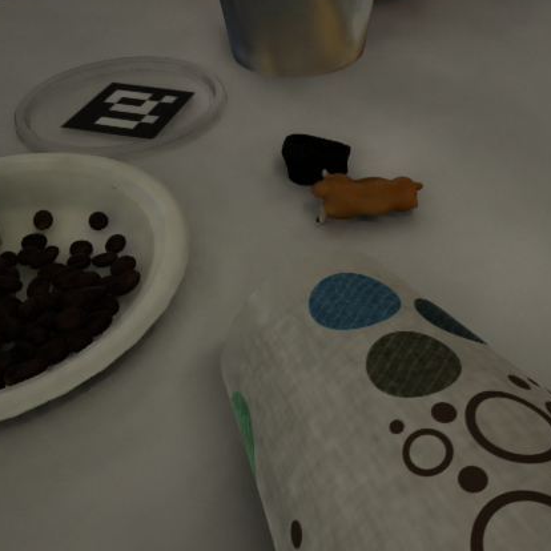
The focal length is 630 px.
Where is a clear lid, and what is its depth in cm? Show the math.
Pixel: (148, 103)
Opposite edges: (13, 119), (227, 101)
Size in pixels = sqrt((227 - 13)^2 + (119 - 101)^2) = 215 px
Real size ≈ 11.6 cm
Distance from the camera = focal length * real size / size in pixels = 630 * 11.6 / 215 = 34.0 cm
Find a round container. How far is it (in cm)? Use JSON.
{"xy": [317, 4], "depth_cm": 34.9}
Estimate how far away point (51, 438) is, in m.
0.195
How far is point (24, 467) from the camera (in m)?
0.188
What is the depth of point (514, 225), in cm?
27.1
